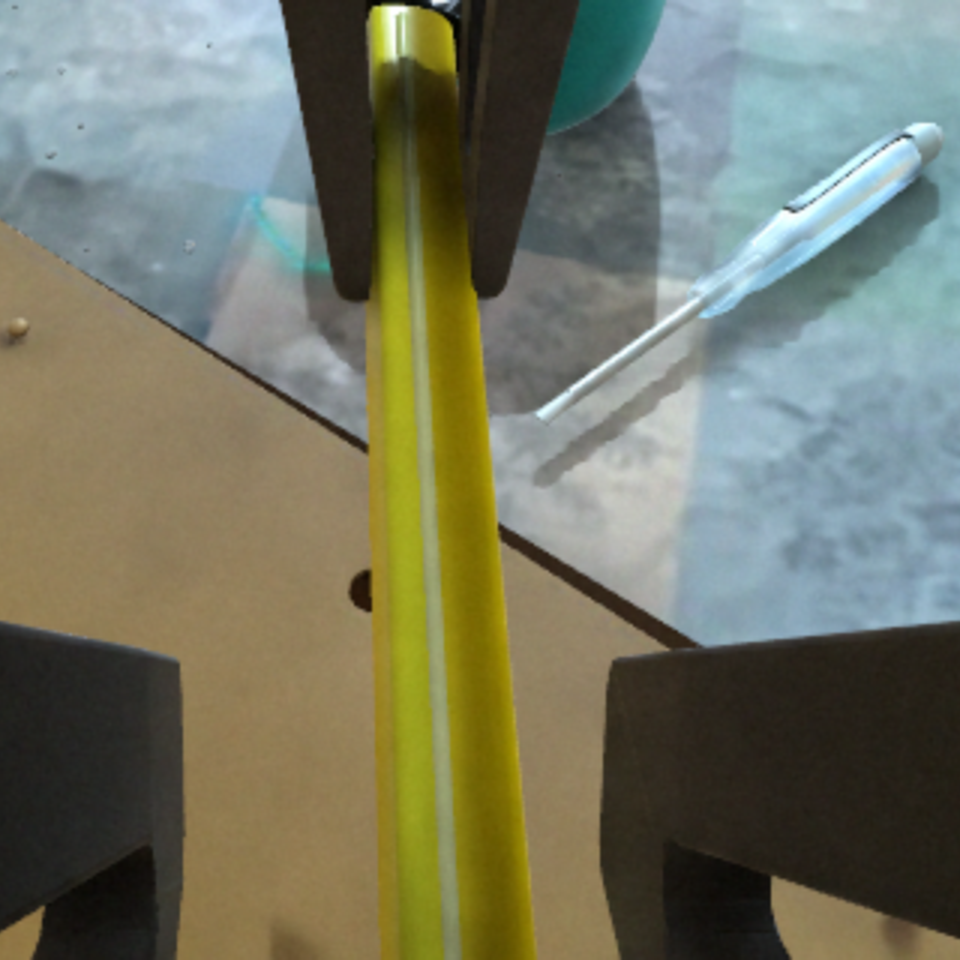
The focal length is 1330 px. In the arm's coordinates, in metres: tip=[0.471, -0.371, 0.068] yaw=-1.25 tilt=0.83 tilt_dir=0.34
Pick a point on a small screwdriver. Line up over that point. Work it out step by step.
Small screwdriver: at (772, 238)
Spot straight below the gripper: (381, 888)
Error right in the picture ~ 0.087 m
Error up in the picture ~ 0.164 m
Picture right, in the arm's axes = (cos(yaw), sin(yaw)) = (cos(-1.25), sin(-1.25)) = (0.315, -0.949)
Picture up, in the arm's axes = (-sin(yaw), cos(yaw)) = (0.949, 0.315)
Move = error right * picture right + error up * picture up = 0.087 * (0.315, -0.949) + 0.164 * (0.949, 0.315) = (0.183, -0.031) m
Target = tip + move = (0.471, -0.371) + (0.183, -0.031) = (0.654, -0.402) m
Distance to move = sqrt(0.183**2 + (-0.031)**2) = 0.186 m
Already lined up (within 0.02 m)? 0.186 >= 0.02, so no
